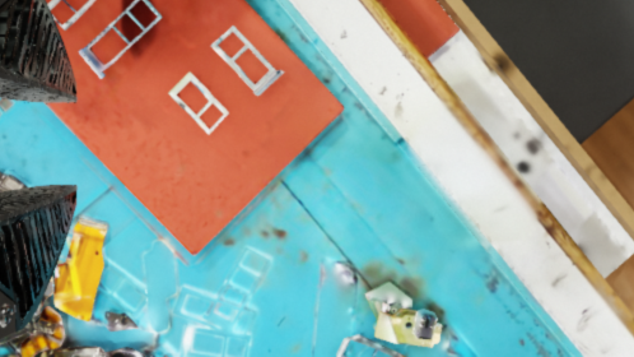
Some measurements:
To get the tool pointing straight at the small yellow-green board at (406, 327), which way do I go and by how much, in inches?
4.2 inches to the right, 3.6 inches down
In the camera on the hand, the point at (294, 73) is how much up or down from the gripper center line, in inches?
1.3 inches up
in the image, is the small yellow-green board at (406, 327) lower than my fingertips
yes
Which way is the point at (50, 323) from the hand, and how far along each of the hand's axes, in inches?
2.5 inches to the left, 3.4 inches down, 4.6 inches forward
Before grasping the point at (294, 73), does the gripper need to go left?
no
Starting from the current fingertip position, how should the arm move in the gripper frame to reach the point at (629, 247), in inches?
9.3 inches to the right, 2.5 inches down, 8.5 inches forward
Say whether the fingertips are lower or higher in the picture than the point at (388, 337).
higher
